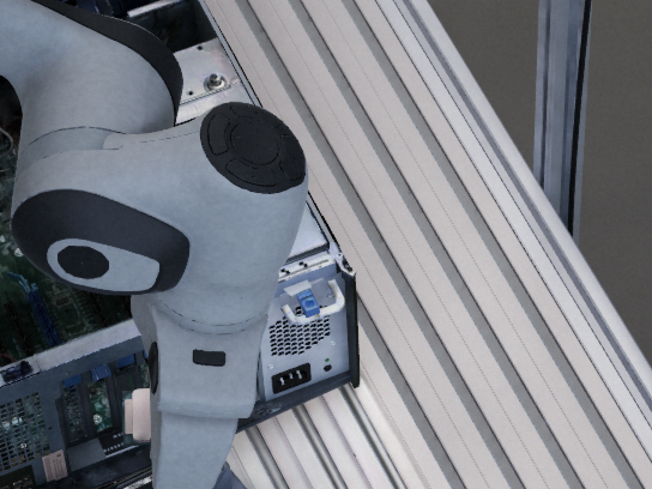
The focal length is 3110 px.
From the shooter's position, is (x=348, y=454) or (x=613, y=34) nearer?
(x=348, y=454)

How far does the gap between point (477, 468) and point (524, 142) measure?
102.5cm

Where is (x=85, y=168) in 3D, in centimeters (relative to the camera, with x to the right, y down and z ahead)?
(-14.6, -4.6, 189.7)

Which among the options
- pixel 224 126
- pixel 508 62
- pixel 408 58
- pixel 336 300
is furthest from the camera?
pixel 508 62

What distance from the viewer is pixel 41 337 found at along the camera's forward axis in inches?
93.85

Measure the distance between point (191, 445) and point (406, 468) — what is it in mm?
380

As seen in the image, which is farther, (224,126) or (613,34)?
(613,34)

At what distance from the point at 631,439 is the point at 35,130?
61.8cm

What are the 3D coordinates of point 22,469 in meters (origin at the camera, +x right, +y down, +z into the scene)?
(-0.223, 0.165, 2.288)

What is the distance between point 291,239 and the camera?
193.7 cm

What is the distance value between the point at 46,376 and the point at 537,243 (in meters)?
0.449

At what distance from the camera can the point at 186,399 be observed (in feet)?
6.441

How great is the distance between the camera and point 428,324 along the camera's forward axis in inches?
95.04

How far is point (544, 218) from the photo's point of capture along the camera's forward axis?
2459 millimetres

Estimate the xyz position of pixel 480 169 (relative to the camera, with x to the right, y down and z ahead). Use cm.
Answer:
(12.3, -6.0, 248.8)

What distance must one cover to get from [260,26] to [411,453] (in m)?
0.433

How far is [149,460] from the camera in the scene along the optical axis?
7.626ft

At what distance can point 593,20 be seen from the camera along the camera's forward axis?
11.169 ft

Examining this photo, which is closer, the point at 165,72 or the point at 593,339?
the point at 165,72

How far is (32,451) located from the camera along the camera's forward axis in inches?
89.39

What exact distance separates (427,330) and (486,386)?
7.1 cm

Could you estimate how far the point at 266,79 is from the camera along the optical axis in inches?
100.23

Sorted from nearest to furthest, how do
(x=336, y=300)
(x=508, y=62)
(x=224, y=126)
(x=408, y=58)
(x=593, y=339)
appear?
(x=224, y=126), (x=336, y=300), (x=593, y=339), (x=408, y=58), (x=508, y=62)
